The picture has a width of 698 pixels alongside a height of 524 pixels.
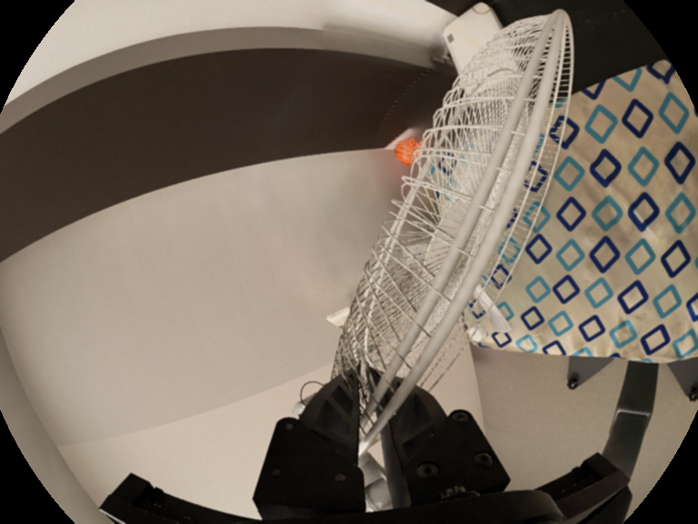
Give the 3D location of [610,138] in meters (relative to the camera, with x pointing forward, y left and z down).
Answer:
(0.217, -0.392, -0.185)

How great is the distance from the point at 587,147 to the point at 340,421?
0.478m

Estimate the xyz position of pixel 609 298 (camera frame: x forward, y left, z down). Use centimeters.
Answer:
(28.2, -44.2, 6.2)

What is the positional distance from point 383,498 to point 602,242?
72.0 cm

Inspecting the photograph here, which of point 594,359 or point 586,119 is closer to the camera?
point 586,119

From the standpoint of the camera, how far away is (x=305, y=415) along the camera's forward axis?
7.7 cm

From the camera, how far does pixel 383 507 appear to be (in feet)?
1.431

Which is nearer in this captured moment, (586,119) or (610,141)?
(610,141)

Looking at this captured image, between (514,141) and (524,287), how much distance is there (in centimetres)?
34.1

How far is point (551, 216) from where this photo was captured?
35.9 cm

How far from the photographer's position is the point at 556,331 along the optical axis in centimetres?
39.1

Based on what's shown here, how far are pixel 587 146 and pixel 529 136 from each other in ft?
1.379

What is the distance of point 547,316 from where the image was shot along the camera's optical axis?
407 mm

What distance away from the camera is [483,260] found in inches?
2.09

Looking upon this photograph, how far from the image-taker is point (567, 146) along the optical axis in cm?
28.9

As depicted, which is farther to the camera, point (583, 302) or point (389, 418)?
point (583, 302)

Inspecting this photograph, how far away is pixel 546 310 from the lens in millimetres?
407

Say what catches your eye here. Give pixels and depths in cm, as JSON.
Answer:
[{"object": "white fan blade", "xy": [493, 316], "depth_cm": 52.6}, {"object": "white wire fan grilles", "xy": [451, 246], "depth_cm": 6.1}]
